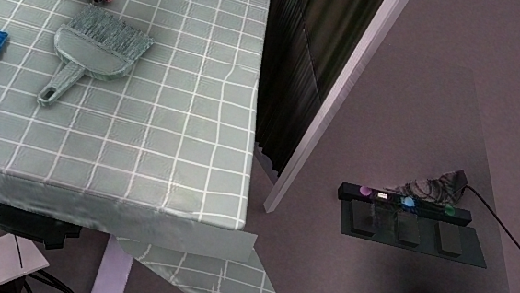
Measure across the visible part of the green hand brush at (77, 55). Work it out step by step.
Physical span ≈ 10.2 cm
Endpoints: (54, 36), (108, 81)
Span in pixels = √((108 − 54)² + (81 − 36)²) = 70 px
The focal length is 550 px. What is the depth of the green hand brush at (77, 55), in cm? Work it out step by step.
Depth = focal length × physical span ÷ span in pixels = 550 × 10.2 ÷ 70 = 80.1 cm
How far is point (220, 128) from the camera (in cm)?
79.4
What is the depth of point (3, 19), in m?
0.801
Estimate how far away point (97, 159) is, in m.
0.708
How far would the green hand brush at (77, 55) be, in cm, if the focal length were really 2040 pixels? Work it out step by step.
Depth = focal length × physical span ÷ span in pixels = 2040 × 10.2 ÷ 70 = 297.3 cm
